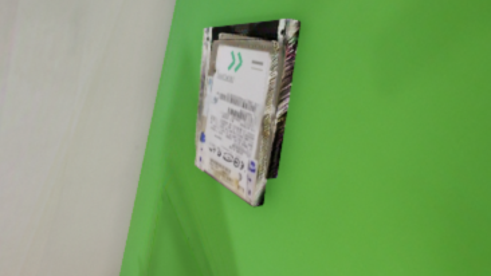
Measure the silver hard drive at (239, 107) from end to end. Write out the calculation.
Actual span ≈ 10.7 cm
Edge pixels: (227, 188), (252, 22)
Span in pixels = sqrt((252 - 227)^2 + (188 - 22)^2) = 168 px
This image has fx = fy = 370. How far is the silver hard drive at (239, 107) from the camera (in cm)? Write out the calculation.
Distance from the camera = focal length * actual span / span in pixels = 370 * 10.7 / 168 = 23.6 cm
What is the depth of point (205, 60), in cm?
27.3
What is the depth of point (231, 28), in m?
0.249
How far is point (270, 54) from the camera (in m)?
0.210
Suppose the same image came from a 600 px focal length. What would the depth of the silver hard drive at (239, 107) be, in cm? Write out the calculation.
Distance from the camera = focal length * actual span / span in pixels = 600 * 10.7 / 168 = 38.2 cm
